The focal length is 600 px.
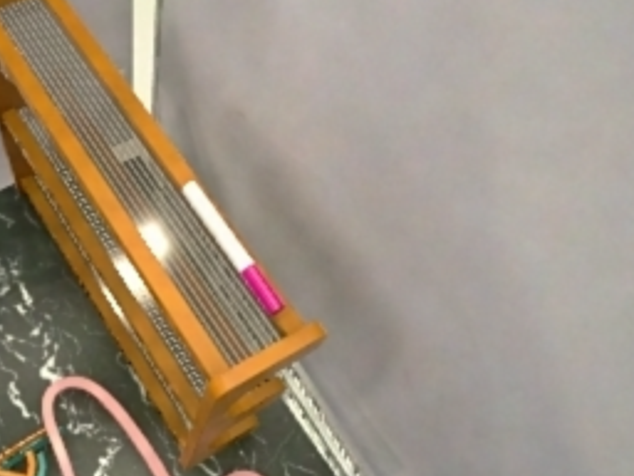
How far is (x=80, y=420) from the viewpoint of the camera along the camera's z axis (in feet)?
2.197

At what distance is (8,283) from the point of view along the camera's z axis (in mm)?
733

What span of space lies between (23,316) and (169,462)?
0.271 m

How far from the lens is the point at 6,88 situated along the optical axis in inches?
25.66

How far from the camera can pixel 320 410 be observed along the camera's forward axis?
820mm

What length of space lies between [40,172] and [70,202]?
53mm

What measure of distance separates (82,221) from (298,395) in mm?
356

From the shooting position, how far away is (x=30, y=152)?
65.5 cm

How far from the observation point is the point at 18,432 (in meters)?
0.639

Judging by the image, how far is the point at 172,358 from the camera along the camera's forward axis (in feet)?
1.888

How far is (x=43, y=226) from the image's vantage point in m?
0.791

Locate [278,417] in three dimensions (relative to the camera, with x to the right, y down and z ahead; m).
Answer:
(-0.053, 0.224, 0.745)

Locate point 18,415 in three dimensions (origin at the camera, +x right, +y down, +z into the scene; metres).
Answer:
(-0.362, 0.212, 0.650)

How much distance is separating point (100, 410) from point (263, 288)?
1.145 feet

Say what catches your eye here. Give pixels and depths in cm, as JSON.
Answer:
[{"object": "brown wooden shelf", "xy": [174, 301], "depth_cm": 46.1}]
